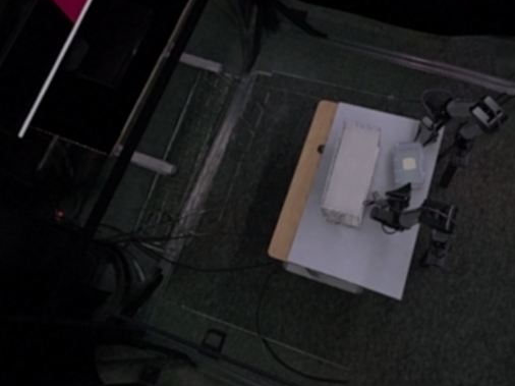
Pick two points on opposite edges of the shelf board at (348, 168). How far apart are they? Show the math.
Physical size ≈ 15.2 cm
Edges: (333, 165), (369, 174)
Size in the image = √((369 − 333)² + (174 − 165)²) = 37 px
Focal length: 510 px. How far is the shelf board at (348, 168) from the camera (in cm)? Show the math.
Distance = focal length × physical size ÷ size in the image = 510 × 15.2 ÷ 37 = 209.5 cm
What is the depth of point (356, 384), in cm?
258.2
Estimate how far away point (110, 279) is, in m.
2.975
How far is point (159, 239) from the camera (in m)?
2.992
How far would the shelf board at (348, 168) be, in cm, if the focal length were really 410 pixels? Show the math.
Distance = focal length × physical size ÷ size in the image = 410 × 15.2 ÷ 37 = 168.4 cm
